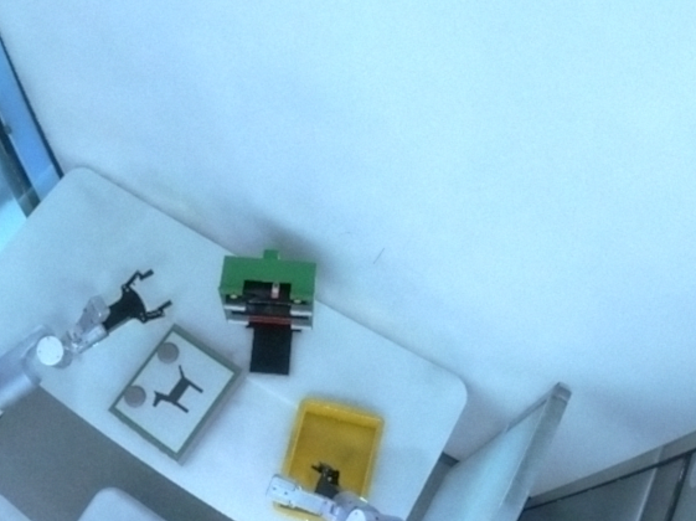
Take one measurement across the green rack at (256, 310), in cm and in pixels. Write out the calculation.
Physical size: about 18.7 cm
Edge pixels: (223, 309), (313, 314)
Apparent size = sqrt((313 - 223)^2 + (314 - 309)^2) = 90 px
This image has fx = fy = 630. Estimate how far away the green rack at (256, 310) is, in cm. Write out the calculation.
Depth = focal length * physical size / apparent size = 630 * 18.7 / 90 = 130.9 cm
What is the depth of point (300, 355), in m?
1.398
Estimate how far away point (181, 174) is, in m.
1.307
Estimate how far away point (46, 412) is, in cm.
192.5
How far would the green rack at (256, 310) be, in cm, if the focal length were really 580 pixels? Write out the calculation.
Depth = focal length * physical size / apparent size = 580 * 18.7 / 90 = 120.5 cm
